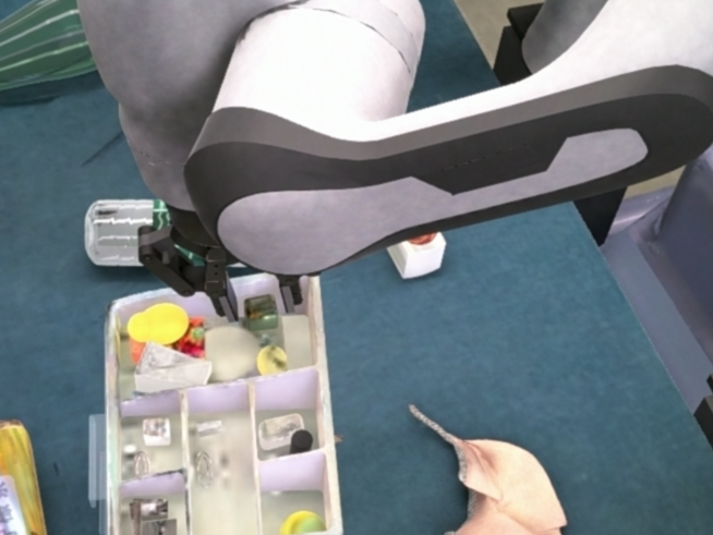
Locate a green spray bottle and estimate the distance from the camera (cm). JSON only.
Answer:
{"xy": [55, 13], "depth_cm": 126.1}

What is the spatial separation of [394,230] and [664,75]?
0.15m

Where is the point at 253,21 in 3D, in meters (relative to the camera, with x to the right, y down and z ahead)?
(-0.053, -0.126, 0.644)

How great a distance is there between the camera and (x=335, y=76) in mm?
606

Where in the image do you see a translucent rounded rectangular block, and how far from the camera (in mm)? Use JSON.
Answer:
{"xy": [273, 427], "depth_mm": 877}

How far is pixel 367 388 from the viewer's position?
1140 mm

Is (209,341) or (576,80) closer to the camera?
(576,80)

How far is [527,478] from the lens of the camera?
1.08 metres

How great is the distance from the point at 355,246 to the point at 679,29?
18.1 centimetres

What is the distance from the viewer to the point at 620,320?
1209 millimetres

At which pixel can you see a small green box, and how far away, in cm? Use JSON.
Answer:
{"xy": [265, 312], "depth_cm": 91.4}

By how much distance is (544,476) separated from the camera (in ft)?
3.56

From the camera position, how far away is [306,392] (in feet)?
2.94

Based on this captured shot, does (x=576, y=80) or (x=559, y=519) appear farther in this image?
(x=559, y=519)

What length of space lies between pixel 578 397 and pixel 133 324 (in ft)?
1.48

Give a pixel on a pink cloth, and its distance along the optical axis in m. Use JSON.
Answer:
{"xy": [523, 531], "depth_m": 1.039}

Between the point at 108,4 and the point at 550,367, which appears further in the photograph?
the point at 550,367

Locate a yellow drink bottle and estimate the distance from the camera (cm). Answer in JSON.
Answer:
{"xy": [15, 509], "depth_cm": 98.2}

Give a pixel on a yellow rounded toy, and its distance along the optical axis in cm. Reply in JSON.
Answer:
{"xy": [161, 326], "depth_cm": 89.5}

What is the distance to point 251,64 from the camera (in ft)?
2.02

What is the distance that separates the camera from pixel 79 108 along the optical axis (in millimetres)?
1304

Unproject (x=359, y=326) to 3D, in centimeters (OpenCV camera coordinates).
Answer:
(0.3, 5.5, 117.9)

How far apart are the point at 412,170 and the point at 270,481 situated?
1.179ft
